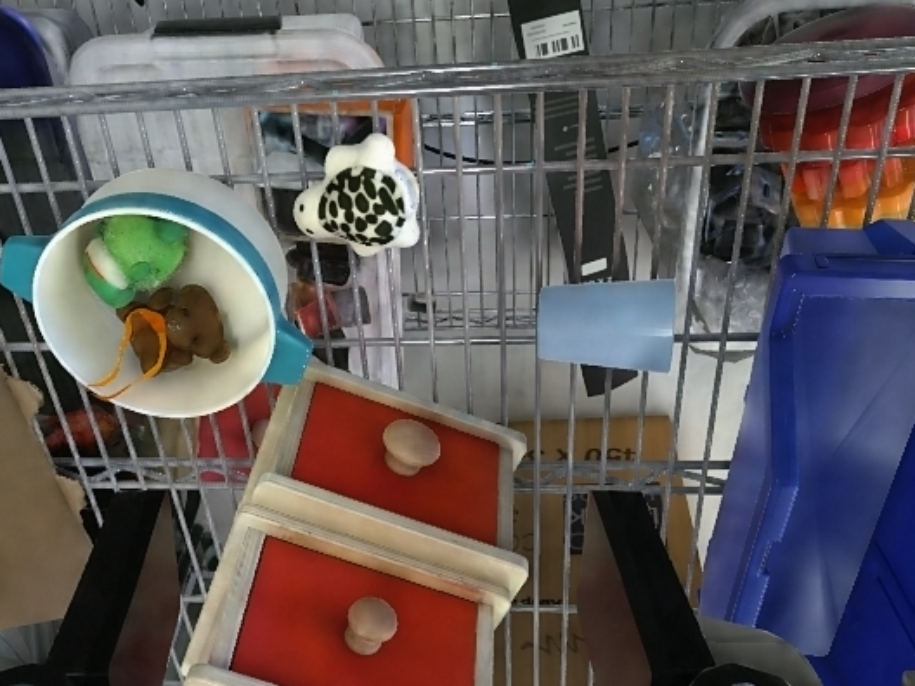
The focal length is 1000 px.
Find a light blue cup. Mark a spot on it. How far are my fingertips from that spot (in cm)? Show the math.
Where the fingertips would meet: pixel (376, 528), depth ≈ 15.0 cm
Light blue cup: pixel (616, 335), depth ≈ 50.4 cm
Forward = object depth - fingertip depth = 50.4 - 15.0 = 35.4 cm
Right of the fingertips ≈ 12.2 cm
Down from the fingertips ≈ -5.9 cm
Straight-line distance = √(forward² + right² + down²) = √(35.4² + 12.2² + (-5.9)²) = 37.9 cm
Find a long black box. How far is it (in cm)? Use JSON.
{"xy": [553, 14], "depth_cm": 90.5}
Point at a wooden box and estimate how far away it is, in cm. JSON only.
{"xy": [423, 454], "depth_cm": 53.6}
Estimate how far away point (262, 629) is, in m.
0.467
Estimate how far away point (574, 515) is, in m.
1.343
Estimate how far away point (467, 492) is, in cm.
55.7
